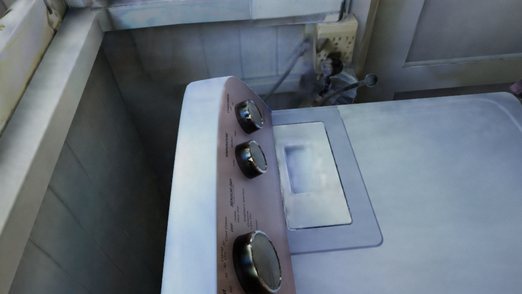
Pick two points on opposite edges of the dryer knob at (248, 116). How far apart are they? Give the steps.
Physical size ~ 5.0 cm
Edges: (241, 101), (256, 131)
Size in the image = sqrt((256 - 241)**2 + (131 - 101)**2) = 34 px
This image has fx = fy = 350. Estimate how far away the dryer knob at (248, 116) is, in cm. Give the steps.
Depth = focal length * physical size / size in the image = 350 * 5.0 / 34 = 51.5 cm
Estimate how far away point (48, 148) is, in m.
0.452
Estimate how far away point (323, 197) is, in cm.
57.5
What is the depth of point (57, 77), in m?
0.521
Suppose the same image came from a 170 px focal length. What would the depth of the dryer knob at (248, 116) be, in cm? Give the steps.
Depth = focal length * physical size / size in the image = 170 * 5.0 / 34 = 25.0 cm
